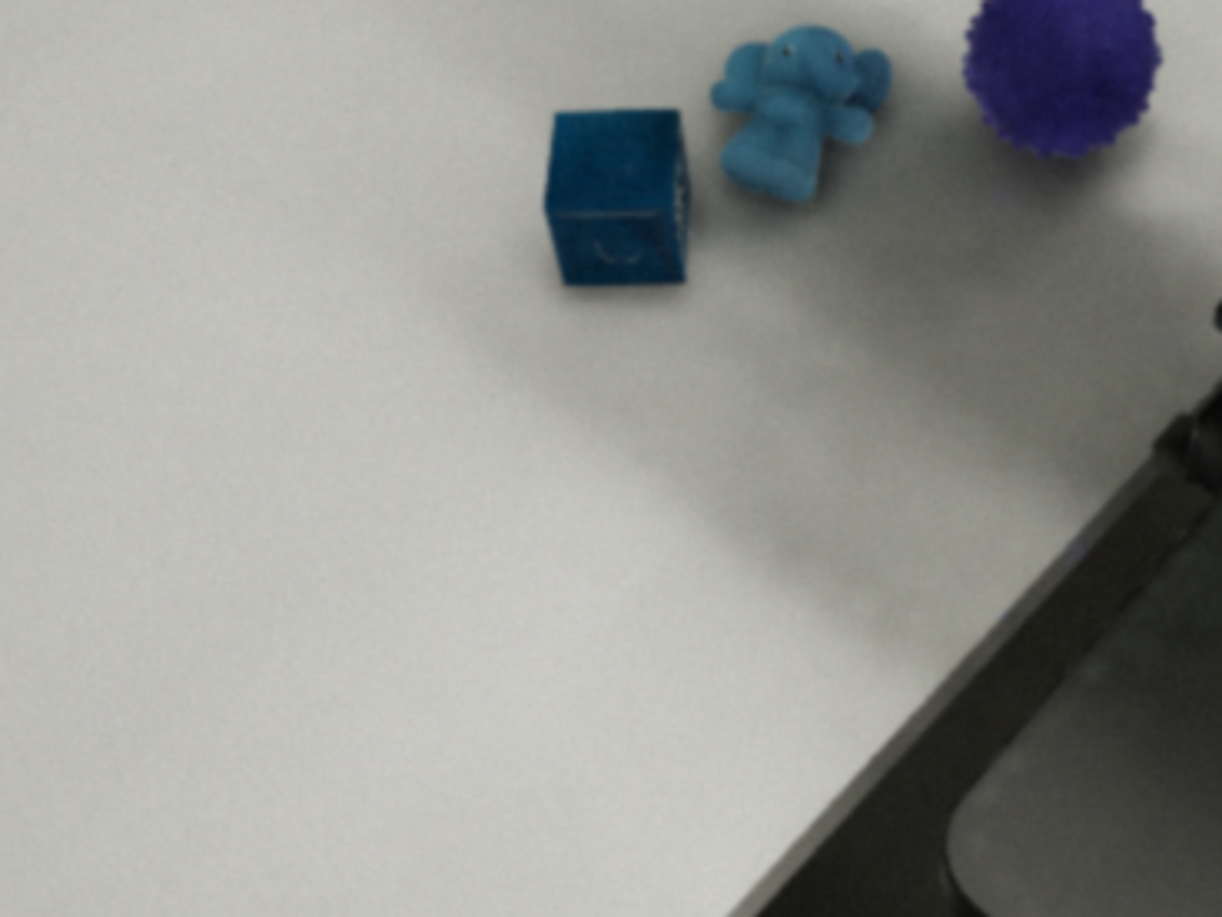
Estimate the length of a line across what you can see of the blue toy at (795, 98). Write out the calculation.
Actual size ≈ 8.6 cm
Endpoints: (753, 191), (828, 26)
Apparent size = √((828 − 753)² + (191 − 26)²) = 181 px
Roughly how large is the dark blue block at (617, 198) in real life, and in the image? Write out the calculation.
Actual size ≈ 7.5 cm
Endpoints: (617, 109), (617, 285)
Apparent size = 285 − 109 = 176 px
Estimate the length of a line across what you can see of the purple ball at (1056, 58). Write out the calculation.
Actual size ≈ 8.5 cm
Endpoints: (963, 58), (1162, 58)
Apparent size = 1162 − 963 = 199 px
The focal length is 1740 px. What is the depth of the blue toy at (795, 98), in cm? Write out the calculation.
Depth = focal length × actual size / apparent size = 1740 × 8.6 / 181 = 82.7 cm
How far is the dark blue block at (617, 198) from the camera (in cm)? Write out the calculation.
Depth = focal length × actual size / apparent size = 1740 × 7.5 / 176 = 74.1 cm
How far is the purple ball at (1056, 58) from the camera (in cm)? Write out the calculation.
Depth = focal length × actual size / apparent size = 1740 × 8.5 / 199 = 74.3 cm
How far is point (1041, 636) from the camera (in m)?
1.47
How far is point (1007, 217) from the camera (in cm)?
76.9
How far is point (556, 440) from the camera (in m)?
0.71
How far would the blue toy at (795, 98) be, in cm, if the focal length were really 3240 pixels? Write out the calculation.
Depth = focal length × actual size / apparent size = 3240 × 8.6 / 181 = 153.9 cm
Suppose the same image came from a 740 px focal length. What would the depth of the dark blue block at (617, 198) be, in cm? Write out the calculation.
Depth = focal length × actual size / apparent size = 740 × 7.5 / 176 = 31.5 cm
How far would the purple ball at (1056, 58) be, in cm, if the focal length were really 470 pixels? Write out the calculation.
Depth = focal length × actual size / apparent size = 470 × 8.5 / 199 = 20.1 cm
